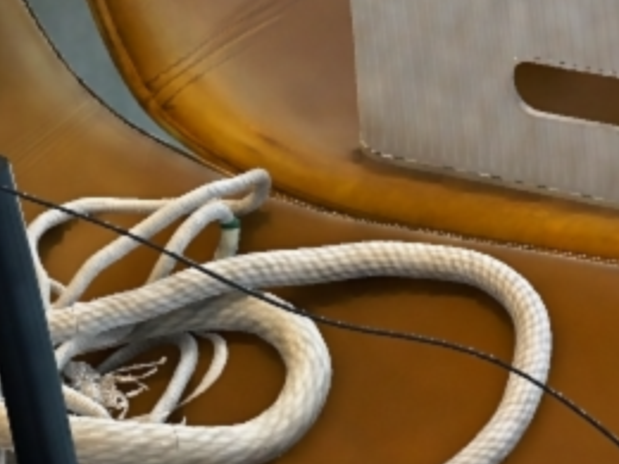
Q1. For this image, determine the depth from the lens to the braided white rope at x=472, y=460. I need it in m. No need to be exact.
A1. 2.4m

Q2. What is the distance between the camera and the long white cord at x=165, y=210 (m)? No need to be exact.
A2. 2.5m

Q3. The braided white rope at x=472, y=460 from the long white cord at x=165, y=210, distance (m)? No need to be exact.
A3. 0.2m

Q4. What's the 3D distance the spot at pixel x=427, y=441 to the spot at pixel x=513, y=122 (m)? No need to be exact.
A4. 0.2m

